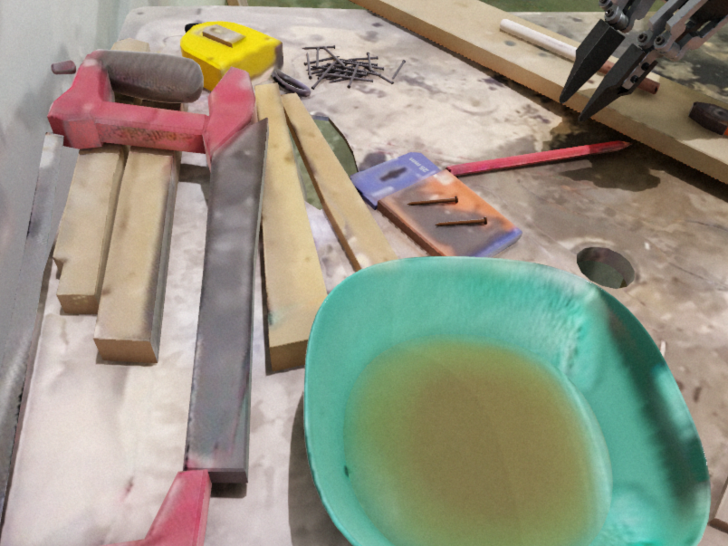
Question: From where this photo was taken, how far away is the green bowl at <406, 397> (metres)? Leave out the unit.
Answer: 0.312

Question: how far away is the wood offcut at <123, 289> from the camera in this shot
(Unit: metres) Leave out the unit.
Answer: 0.341

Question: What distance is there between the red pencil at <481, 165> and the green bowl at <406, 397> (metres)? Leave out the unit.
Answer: 0.224

